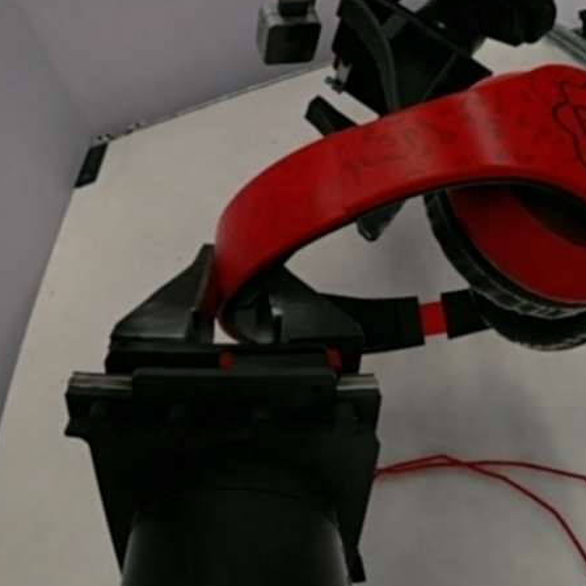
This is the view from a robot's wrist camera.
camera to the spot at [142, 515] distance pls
11.8 centimetres
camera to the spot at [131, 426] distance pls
12.3 centimetres
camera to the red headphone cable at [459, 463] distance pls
29.9 centimetres
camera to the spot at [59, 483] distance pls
36.9 centimetres
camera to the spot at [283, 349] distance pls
13.5 centimetres
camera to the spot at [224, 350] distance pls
13.3 centimetres
